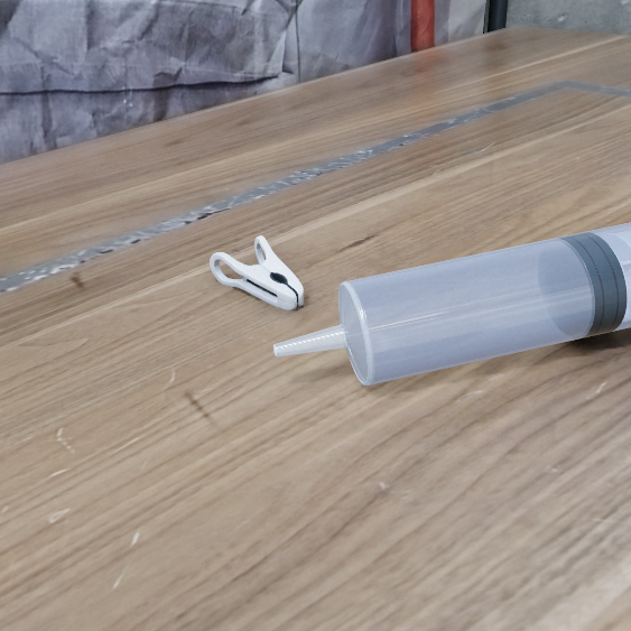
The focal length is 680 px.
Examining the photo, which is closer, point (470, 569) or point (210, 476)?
point (470, 569)

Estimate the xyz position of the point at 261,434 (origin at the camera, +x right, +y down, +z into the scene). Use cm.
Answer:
(-2.4, 5.0, 29.1)

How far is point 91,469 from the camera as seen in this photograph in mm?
279

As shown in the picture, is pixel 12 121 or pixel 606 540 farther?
pixel 12 121

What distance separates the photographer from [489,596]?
0.728ft

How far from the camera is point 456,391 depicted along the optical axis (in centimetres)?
30.6

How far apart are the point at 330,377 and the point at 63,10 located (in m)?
0.516

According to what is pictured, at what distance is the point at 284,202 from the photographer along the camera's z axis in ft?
1.648

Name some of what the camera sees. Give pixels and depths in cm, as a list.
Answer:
- clear syringe [414, 304]: 28.8 cm
- white clothespin [287, 291]: 36.7 cm

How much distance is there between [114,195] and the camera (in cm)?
54.3

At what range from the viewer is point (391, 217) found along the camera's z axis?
46.4cm

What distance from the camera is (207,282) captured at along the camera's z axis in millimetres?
406

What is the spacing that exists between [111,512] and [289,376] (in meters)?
0.103

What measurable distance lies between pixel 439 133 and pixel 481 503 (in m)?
0.422

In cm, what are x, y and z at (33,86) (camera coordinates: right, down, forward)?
(-27.9, -22.5, 64.4)

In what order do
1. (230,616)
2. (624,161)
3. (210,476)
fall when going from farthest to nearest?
1. (624,161)
2. (210,476)
3. (230,616)

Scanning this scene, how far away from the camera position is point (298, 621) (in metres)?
0.218

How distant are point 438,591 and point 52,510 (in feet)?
0.479
